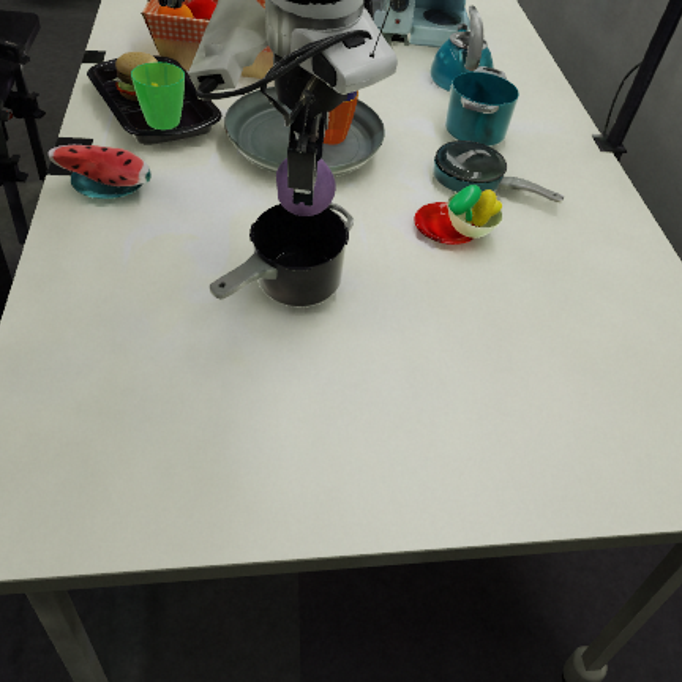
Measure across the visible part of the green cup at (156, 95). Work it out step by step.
Actual size ≈ 6.7 cm
Edge pixels: (137, 95), (183, 95)
Apparent size = 183 - 137 = 46 px
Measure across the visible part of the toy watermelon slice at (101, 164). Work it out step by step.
Actual size ≈ 13.3 cm
Edge pixels: (48, 157), (151, 172)
Apparent size = √((151 - 48)² + (172 - 157)²) = 104 px
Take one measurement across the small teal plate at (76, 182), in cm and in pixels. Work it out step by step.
Actual size ≈ 8.3 cm
Edge pixels: (71, 182), (130, 192)
Apparent size = √((130 - 71)² + (192 - 182)²) = 60 px
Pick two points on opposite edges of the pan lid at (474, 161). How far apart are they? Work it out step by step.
Actual size ≈ 11.3 cm
Edge pixels: (437, 161), (506, 161)
Apparent size = 506 - 437 = 69 px
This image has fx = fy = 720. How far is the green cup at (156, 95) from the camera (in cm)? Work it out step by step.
Distance = focal length × actual size / apparent size = 720 × 6.7 / 46 = 104.9 cm
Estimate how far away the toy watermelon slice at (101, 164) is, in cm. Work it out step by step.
Distance = focal length × actual size / apparent size = 720 × 13.3 / 104 = 92.1 cm
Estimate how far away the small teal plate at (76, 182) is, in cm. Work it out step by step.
Distance = focal length × actual size / apparent size = 720 × 8.3 / 60 = 99.6 cm
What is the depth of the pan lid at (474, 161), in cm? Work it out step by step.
Distance = focal length × actual size / apparent size = 720 × 11.3 / 69 = 117.9 cm
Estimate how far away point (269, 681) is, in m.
1.323
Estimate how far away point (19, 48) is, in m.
1.133
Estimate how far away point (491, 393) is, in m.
0.836
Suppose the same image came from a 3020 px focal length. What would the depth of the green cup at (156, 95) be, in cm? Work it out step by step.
Distance = focal length × actual size / apparent size = 3020 × 6.7 / 46 = 439.9 cm
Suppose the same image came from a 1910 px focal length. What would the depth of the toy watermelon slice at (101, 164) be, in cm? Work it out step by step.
Distance = focal length × actual size / apparent size = 1910 × 13.3 / 104 = 244.3 cm
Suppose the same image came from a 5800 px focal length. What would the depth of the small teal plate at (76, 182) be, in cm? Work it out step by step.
Distance = focal length × actual size / apparent size = 5800 × 8.3 / 60 = 802.3 cm
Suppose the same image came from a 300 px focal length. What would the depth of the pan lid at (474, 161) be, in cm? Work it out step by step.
Distance = focal length × actual size / apparent size = 300 × 11.3 / 69 = 49.1 cm
